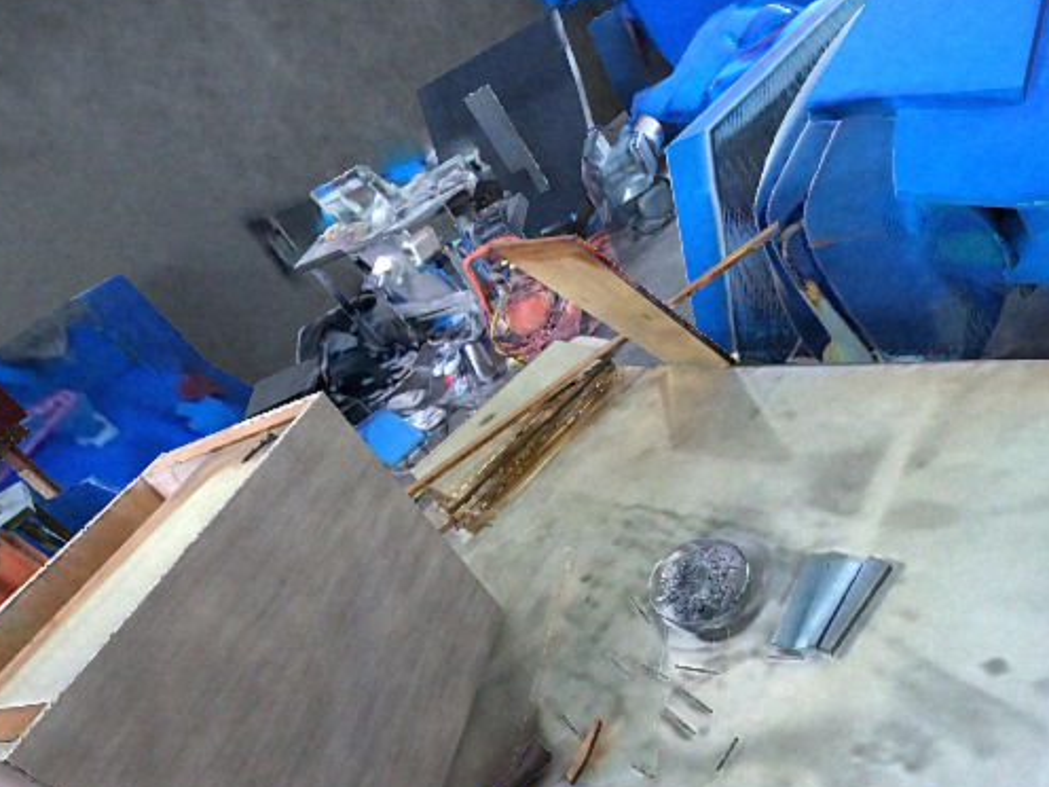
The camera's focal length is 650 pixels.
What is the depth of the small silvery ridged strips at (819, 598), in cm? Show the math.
Real size ≈ 7.2 cm
Endpoints: (793, 588), (860, 615)
Size in the image = √((860 − 793)² + (615 − 588)²) = 72 px
Distance = focal length × real size / size in the image = 650 × 7.2 / 72 = 65.0 cm
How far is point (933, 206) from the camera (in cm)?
129.0
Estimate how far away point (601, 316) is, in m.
1.090
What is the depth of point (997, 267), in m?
1.559
